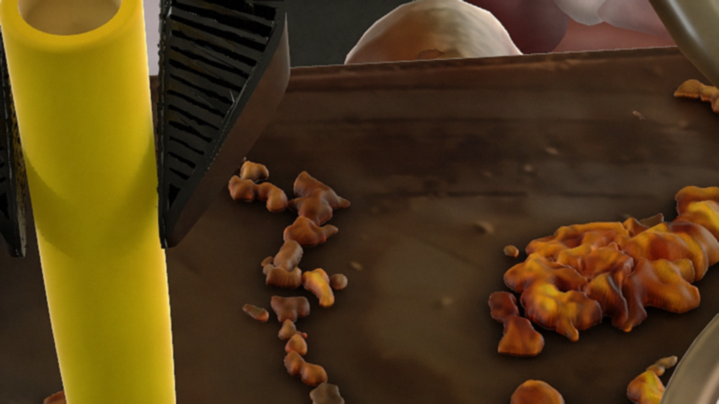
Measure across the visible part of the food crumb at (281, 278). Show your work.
Actual size ≈ 1.1 cm
Edge pixels: (265, 278), (301, 278)
Size in pixels = 301 − 265 = 36 px
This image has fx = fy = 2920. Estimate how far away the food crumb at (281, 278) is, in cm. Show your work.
Depth = focal length × actual size ÷ size in pixels = 2920 × 1.1 ÷ 36 = 89.2 cm
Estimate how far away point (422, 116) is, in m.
1.03
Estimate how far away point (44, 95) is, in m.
0.59
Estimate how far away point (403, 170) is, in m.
1.00
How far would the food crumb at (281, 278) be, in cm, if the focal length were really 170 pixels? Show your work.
Depth = focal length × actual size ÷ size in pixels = 170 × 1.1 ÷ 36 = 5.2 cm
